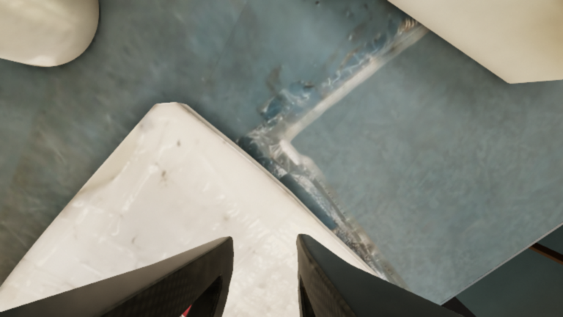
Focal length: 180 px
Prompt: What's the range from the camera to point 229,288?
Response: 15.1 cm

Prompt: How far from the camera would you say point 465,292 is?
Response: 118.8 cm

Prompt: Give me the depth of point 211,144.
Response: 12.5 cm

Prompt: How far away from the viewer does point 109,243 sit?
Response: 13.5 cm

Prompt: Give the 3D distance separating point 167,157 and point 81,1.
Response: 10.2 cm

Prompt: What is the true 3D distance from point 465,292 to point 211,144?
Response: 189.1 cm

